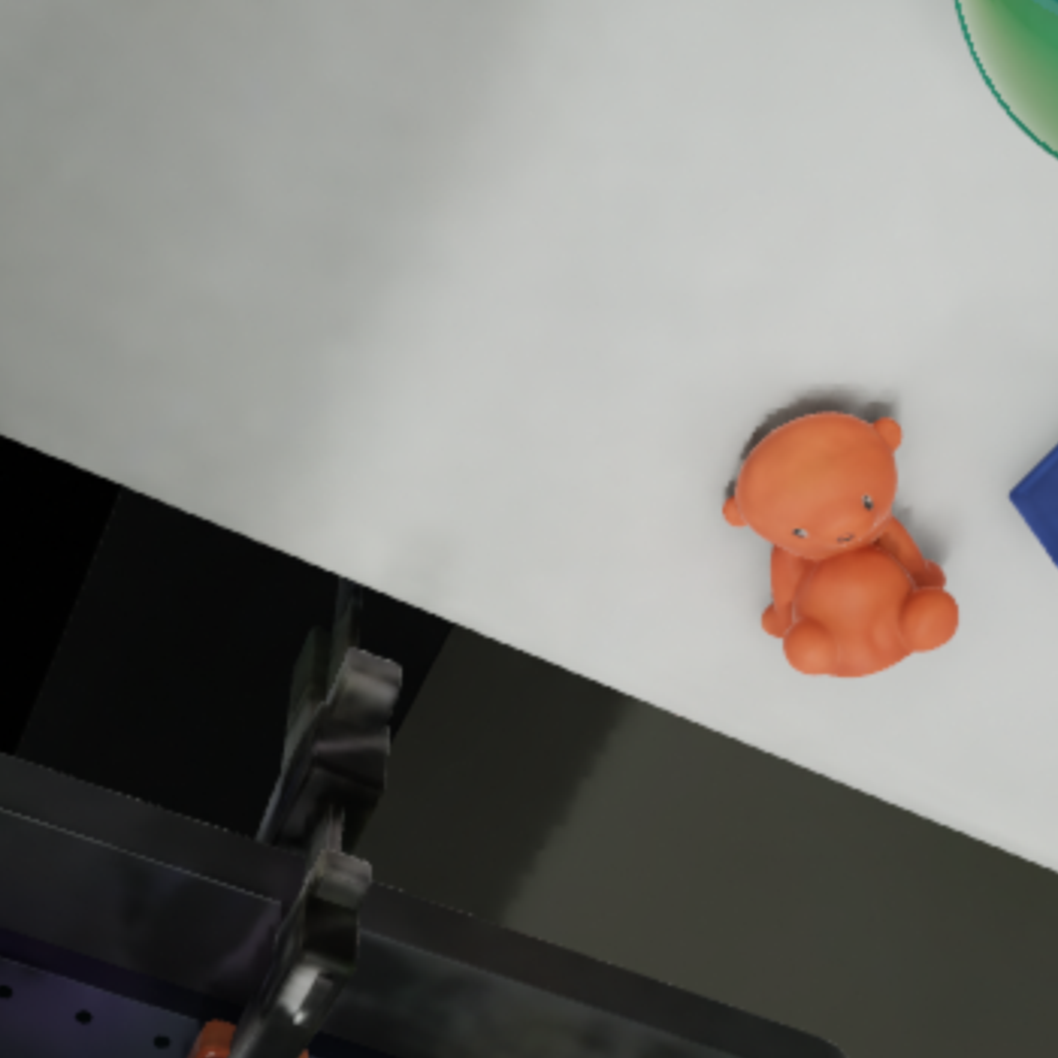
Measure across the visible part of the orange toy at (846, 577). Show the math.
Actual size ≈ 8.8 cm
Edges: (794, 420), (877, 670)
Size in the image = sqrt((877 - 794)^2 + (670 - 420)^2) = 263 px
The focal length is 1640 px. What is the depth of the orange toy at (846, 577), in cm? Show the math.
Distance = focal length * actual size / size in the image = 1640 * 8.8 / 263 = 54.9 cm
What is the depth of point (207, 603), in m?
1.045
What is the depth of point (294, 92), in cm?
50.3
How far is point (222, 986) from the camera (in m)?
0.521
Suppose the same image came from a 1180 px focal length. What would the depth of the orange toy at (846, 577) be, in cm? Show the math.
Distance = focal length * actual size / size in the image = 1180 * 8.8 / 263 = 39.5 cm
